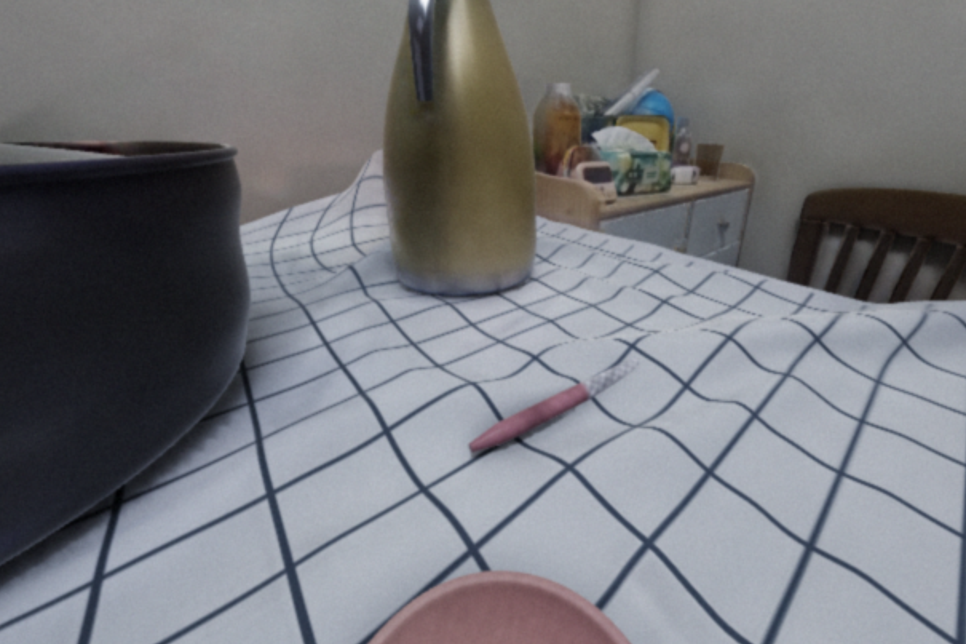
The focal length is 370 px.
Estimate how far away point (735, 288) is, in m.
0.34
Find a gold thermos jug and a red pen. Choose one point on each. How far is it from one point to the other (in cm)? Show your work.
Gold thermos jug: at (479, 234), depth ≈ 30.3 cm
Red pen: at (495, 435), depth ≈ 16.8 cm
Difference in the image plane ≈ 10.7 cm
Depth difference = 30.3 − 16.8 = 13.5 cm
Straight-line distance = √(difference in the image plane² + depth difference²) = √(10.7² + 13.5²) = 17.2 cm
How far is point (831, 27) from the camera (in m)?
0.74
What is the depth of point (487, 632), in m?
0.09
